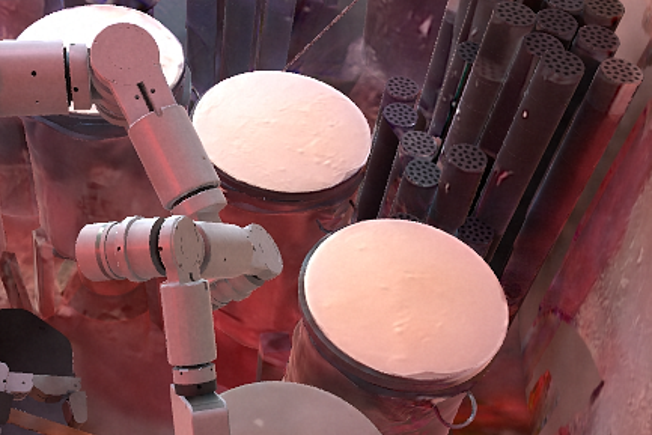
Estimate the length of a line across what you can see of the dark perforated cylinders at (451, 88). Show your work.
Actual size ≈ 25.8 cm
Edge pixels: (433, 139), (470, 40)
Apparent size = sqrt((470 - 433)^2 + (139 - 40)^2) = 106 px
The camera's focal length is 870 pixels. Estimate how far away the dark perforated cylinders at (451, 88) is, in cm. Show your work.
Distance from the camera = focal length * actual size / apparent size = 870 * 25.8 / 106 = 211.8 cm
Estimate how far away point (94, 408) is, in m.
2.35
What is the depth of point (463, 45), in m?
2.01
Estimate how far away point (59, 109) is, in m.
1.34
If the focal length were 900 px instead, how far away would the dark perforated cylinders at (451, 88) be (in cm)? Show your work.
Distance from the camera = focal length * actual size / apparent size = 900 * 25.8 / 106 = 219.1 cm
